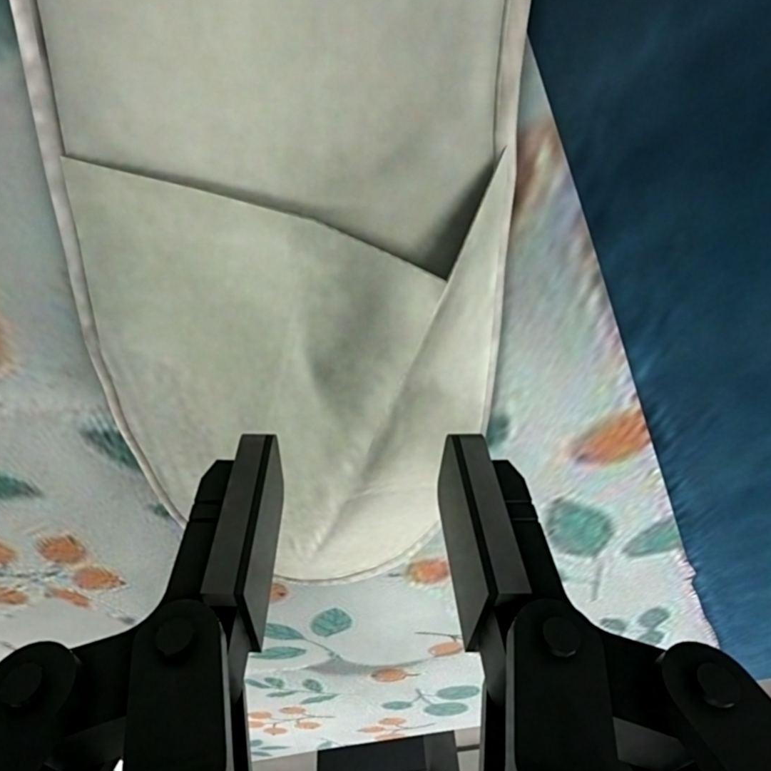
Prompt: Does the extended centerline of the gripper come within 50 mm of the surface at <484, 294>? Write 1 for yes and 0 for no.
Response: 1

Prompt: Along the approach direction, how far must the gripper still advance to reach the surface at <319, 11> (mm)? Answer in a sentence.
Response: It's 38 mm.

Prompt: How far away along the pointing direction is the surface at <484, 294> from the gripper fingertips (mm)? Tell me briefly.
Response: 34 mm forward.

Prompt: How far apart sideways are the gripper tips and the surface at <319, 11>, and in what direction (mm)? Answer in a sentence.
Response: That's 7 mm left.

